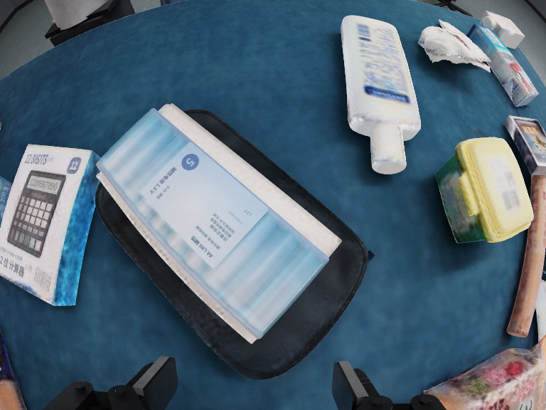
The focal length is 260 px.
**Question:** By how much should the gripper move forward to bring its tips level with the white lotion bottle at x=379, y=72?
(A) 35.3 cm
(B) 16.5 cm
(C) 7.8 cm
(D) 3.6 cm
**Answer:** C

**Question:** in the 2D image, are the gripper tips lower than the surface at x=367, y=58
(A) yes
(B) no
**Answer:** A

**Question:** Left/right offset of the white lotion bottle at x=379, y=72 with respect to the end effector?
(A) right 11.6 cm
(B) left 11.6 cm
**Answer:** A

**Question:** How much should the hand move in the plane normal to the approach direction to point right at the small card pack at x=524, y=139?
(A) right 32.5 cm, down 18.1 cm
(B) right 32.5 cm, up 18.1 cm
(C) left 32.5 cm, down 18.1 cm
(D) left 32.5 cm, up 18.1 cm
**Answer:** B

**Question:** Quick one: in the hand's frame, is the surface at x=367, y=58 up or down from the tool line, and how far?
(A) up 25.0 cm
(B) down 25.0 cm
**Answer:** A

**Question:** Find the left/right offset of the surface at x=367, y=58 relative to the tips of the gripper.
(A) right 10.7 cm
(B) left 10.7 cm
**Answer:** A

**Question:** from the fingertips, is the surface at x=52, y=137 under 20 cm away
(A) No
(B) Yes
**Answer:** A

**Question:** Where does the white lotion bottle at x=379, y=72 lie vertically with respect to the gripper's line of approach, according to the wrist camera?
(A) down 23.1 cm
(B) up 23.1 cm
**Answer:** B

